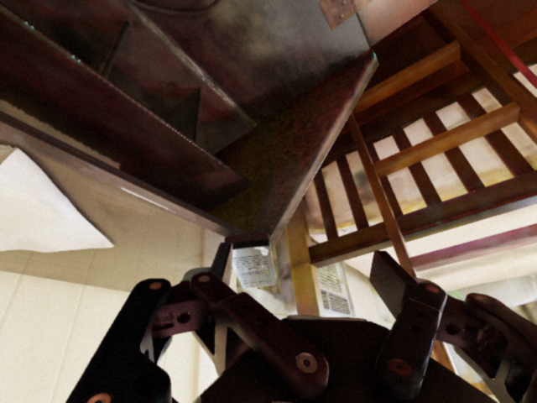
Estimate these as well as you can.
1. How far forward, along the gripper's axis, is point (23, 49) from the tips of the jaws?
11.5 cm
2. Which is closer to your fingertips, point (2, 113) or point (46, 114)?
point (2, 113)
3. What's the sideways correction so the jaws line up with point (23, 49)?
23.9 cm to the left
